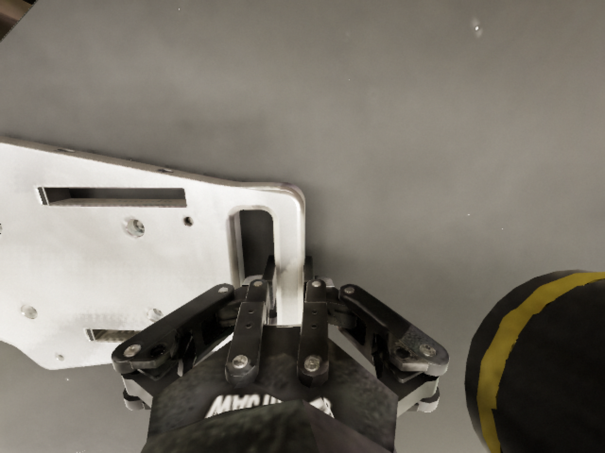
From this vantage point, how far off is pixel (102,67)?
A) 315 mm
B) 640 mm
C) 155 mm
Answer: C
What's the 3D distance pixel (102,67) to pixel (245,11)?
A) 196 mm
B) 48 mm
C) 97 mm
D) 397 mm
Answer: C
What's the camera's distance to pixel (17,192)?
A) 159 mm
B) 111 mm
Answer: A
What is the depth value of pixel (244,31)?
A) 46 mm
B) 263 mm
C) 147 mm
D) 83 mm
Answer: C
